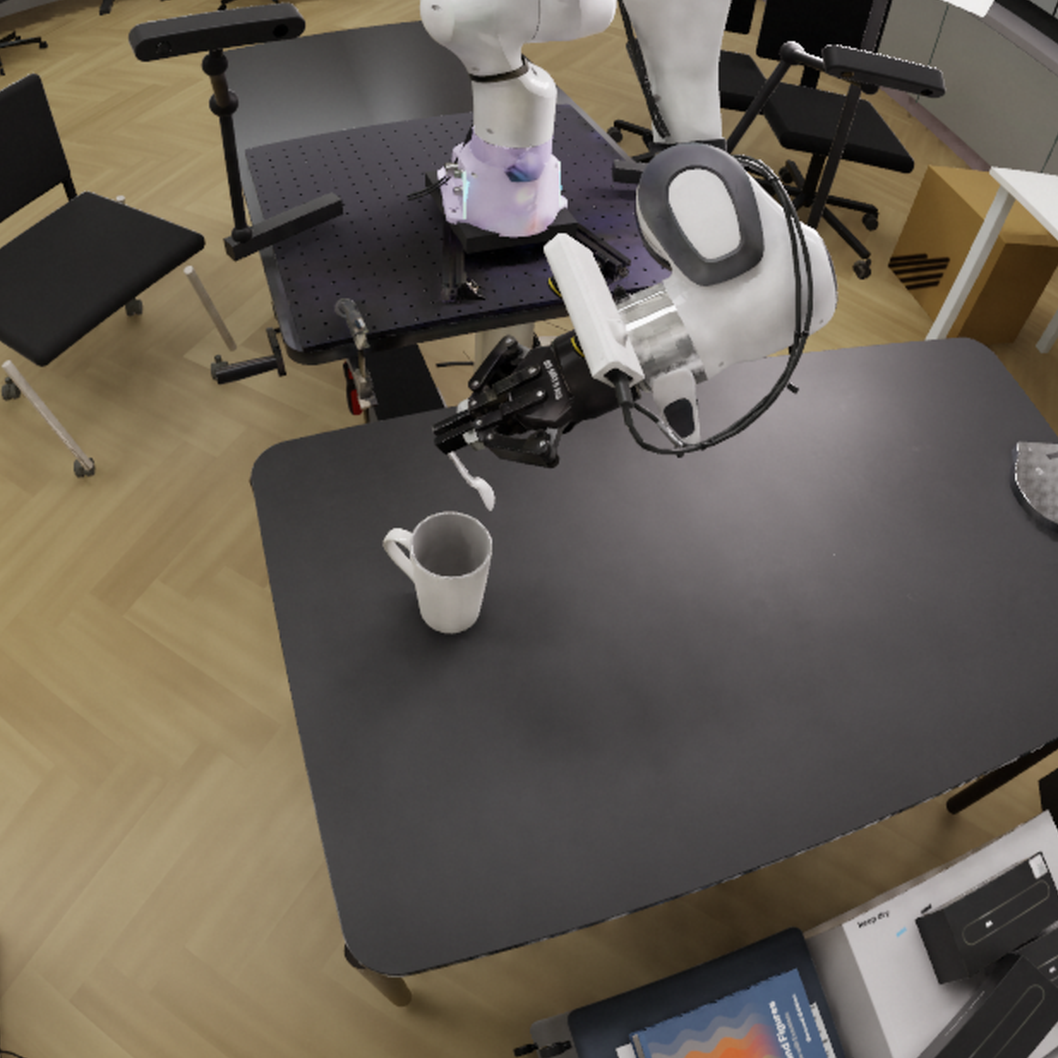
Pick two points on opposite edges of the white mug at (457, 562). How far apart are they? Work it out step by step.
True size: about 9.5 cm
Edge pixels: (415, 587), (491, 544)
Size in the image = sqrt((491 - 415)^2 + (587 - 544)^2) = 87 px
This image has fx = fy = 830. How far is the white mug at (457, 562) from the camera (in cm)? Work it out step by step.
Distance = focal length * true size / size in the image = 830 * 9.5 / 87 = 90.6 cm
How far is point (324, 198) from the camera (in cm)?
114.9
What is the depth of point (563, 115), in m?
1.395
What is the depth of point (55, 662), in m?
1.783
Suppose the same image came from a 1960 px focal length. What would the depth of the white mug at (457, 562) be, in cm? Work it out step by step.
Distance = focal length * true size / size in the image = 1960 * 9.5 / 87 = 214.0 cm
